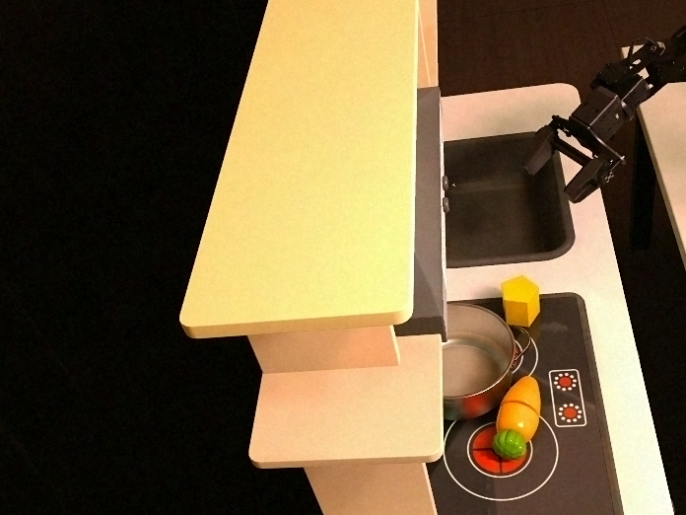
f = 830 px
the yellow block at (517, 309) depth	87.1 centimeters
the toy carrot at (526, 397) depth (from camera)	78.3 centimeters
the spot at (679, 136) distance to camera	124.0 centimeters
